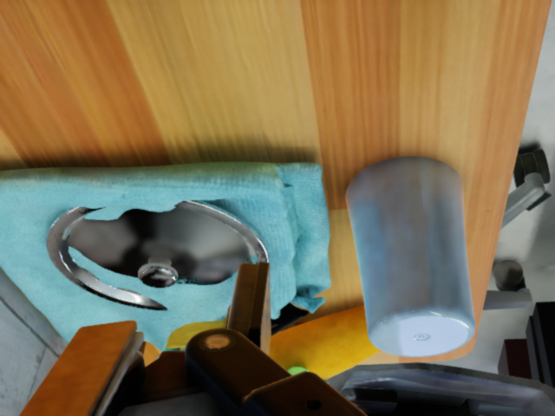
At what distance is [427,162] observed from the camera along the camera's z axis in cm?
25.8

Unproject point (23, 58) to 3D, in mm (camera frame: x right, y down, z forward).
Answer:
(-86, -51, 223)

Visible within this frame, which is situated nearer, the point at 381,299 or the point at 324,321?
the point at 381,299

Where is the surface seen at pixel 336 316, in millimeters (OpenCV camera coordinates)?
(32, 59, 357)

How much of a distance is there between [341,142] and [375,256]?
0.05 meters

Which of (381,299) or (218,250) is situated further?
(218,250)

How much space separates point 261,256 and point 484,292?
0.13 m

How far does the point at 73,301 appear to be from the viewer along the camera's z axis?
1.109ft

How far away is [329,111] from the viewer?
241mm

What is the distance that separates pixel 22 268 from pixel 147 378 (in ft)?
0.71

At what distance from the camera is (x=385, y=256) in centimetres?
24.2

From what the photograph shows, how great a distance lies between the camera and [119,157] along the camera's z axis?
26.3 cm

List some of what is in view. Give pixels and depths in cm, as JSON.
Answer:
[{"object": "light blue cup", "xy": [411, 194], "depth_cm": 25.1}, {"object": "pot lid", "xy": [123, 242], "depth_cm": 28.4}]

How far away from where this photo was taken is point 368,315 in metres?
0.24

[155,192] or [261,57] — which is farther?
[155,192]

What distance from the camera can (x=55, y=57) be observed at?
222 mm

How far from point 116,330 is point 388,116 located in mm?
155

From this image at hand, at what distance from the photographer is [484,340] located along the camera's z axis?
5.637 ft
